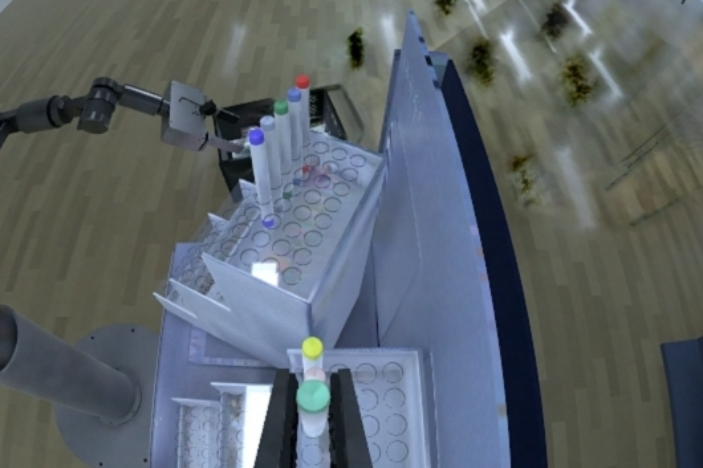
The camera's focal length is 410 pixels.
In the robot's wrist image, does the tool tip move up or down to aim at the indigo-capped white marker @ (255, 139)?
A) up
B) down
A) up
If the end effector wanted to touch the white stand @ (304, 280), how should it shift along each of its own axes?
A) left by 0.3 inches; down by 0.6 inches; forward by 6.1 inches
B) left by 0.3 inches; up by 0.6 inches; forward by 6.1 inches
A) left by 0.3 inches; down by 0.6 inches; forward by 6.1 inches
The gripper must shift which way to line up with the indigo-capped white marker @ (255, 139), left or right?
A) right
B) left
B) left
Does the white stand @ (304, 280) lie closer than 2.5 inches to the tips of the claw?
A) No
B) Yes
A) No
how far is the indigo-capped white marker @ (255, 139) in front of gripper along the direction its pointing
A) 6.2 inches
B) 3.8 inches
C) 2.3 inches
A) 6.2 inches
